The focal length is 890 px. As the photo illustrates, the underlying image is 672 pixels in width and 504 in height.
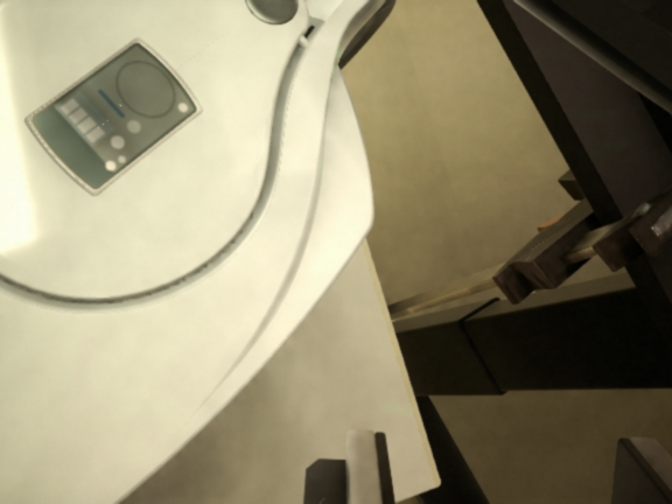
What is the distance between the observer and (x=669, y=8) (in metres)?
0.44

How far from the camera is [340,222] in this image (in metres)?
0.23

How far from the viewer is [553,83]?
0.43 meters

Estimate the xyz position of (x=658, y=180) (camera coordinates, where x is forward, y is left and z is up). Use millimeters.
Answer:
(437, -158, 35)

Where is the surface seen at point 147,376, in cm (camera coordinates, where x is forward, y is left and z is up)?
(20.3, 4.3, -2.8)

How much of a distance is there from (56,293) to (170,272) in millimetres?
26

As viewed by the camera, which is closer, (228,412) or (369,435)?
(369,435)

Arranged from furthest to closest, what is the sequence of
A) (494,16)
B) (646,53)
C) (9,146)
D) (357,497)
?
(494,16)
(9,146)
(357,497)
(646,53)

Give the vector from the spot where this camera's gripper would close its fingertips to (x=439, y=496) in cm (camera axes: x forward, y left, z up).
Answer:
(99.7, -10.5, -27.6)

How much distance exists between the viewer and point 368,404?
1.595 ft

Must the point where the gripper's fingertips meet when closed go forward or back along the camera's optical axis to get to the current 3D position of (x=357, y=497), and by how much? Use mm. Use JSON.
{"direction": "back", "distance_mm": 31}

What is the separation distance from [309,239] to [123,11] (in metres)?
0.07

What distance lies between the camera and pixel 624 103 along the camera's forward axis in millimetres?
439

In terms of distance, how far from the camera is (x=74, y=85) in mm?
206

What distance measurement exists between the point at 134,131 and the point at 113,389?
2.36 inches

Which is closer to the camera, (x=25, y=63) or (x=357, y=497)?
(x=357, y=497)

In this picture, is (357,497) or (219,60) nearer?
(357,497)

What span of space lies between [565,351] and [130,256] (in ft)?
1.74

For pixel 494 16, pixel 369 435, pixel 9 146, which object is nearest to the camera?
pixel 369 435

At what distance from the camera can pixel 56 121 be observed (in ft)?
0.67

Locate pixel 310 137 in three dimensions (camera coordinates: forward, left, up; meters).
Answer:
(0.226, 0.006, 0.029)

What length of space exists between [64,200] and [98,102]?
0.03 m

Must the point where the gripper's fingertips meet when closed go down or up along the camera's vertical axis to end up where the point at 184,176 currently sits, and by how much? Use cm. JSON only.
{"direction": "up", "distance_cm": 6.1}

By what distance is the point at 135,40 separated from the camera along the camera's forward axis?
214 millimetres

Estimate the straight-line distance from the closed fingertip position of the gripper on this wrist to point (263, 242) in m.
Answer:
0.08

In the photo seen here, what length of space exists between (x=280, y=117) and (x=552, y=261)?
263 mm

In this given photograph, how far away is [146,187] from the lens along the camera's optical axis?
207 millimetres
